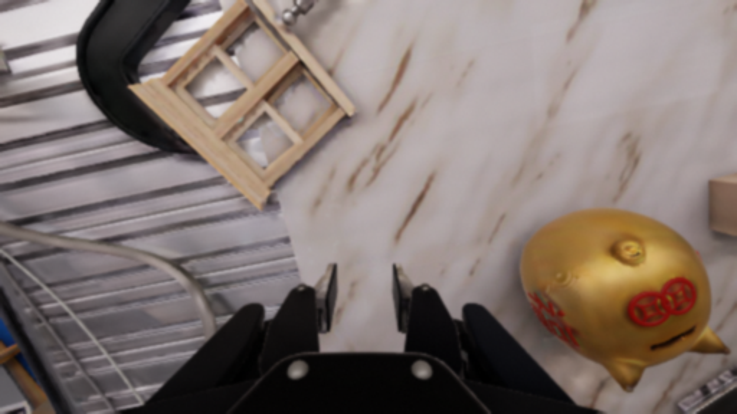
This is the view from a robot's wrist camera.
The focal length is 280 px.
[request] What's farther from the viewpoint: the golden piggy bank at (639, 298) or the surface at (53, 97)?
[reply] the surface at (53, 97)
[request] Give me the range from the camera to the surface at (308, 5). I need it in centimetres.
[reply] 24.7 cm
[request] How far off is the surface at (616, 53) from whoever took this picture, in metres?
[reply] 0.281 m
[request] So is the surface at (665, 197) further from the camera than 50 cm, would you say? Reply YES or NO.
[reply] NO
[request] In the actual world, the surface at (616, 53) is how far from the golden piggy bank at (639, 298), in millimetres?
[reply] 234 mm
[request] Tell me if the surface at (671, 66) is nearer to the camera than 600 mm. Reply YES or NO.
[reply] YES
